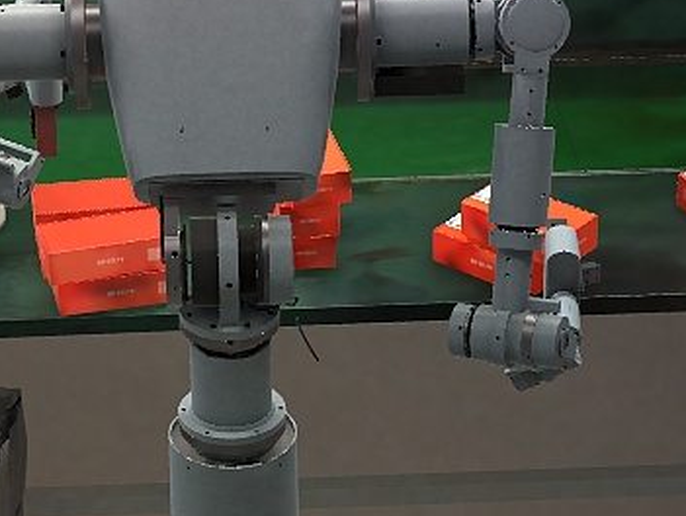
Find the depth of the point at 4,77. Answer in cm. Reply in plain English.
Looks like 310 cm.
Find the depth of the point at 262,511. Answer in cm. Reply in plain English.
Its depth is about 318 cm.
Next, the distance between the point at 184,313 and the point at 374,282. Answer in cm. Reply in plain English.
Somewhere around 76 cm.
what depth is the point at 184,313 at
Answer in cm. Reply in plain English.
310 cm, roughly.
What depth does the camera see the point at 374,282 at? Answer in cm. Reply in plain English.
The depth is 382 cm.
Could you tell me how far apart the point at 200,356 and the point at 202,16 really are? Answer in cm. Reply in plain English.
Around 41 cm.
Please verify whether the lens is less than 100 cm from the point at 200,356. Reply YES or NO.
NO
What's the length of the vector from the point at 4,77 to the point at 389,83? Answer in cm. Reply in plain English.
It comes to 47 cm.
